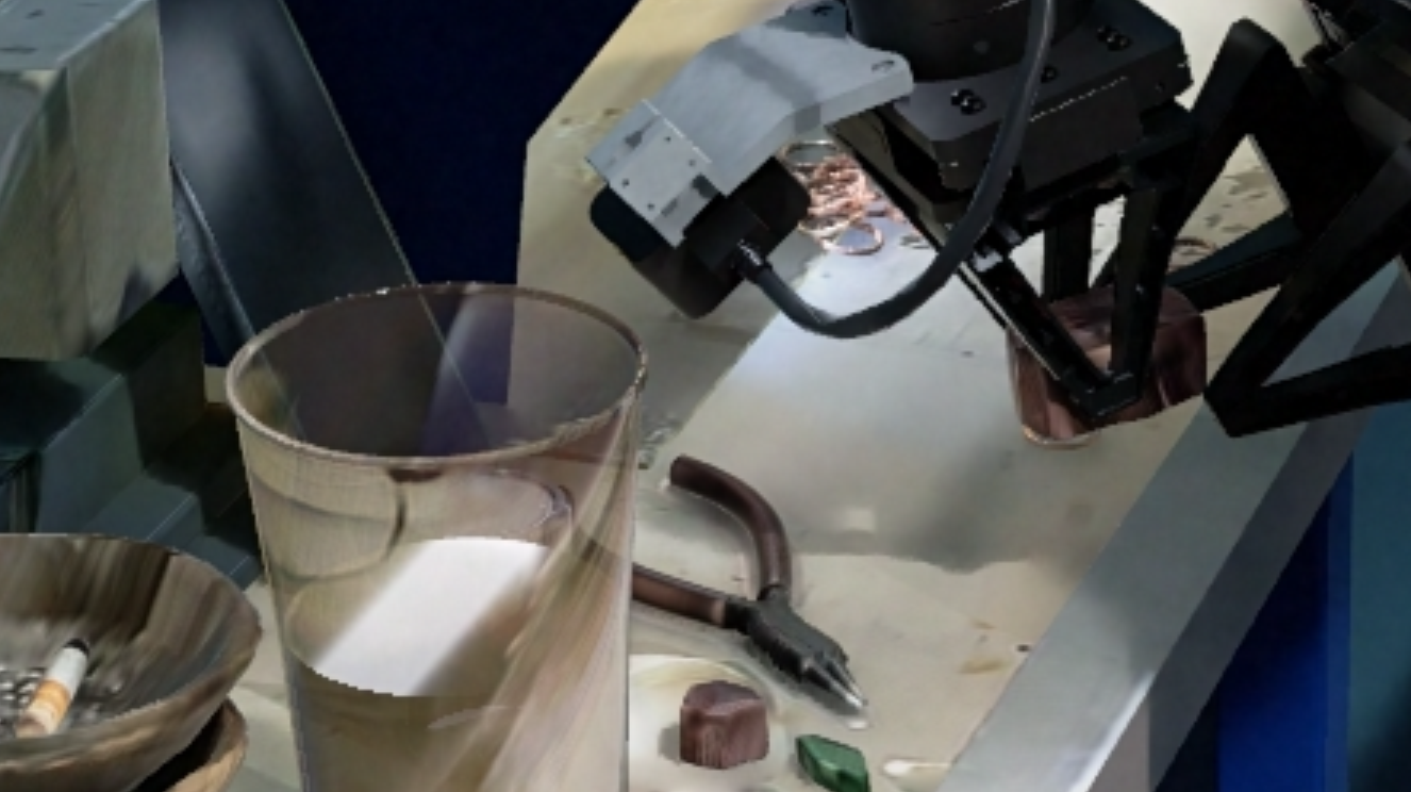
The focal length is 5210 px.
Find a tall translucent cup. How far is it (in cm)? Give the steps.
Position in the image: (502, 678)
Endpoints: (277, 645), (628, 645)
Span in the image = 628 - 277 = 351 px
Physical span ≈ 7.3 cm
Depth = focal length · physical span / span in the image = 5210 · 7.3 / 351 = 108.4 cm
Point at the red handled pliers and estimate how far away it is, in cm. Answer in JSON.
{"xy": [735, 496], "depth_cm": 135.3}
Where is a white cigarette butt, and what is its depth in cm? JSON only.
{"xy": [75, 659], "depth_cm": 115.3}
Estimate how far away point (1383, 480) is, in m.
1.879
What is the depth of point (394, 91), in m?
1.398
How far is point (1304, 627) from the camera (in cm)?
179.8
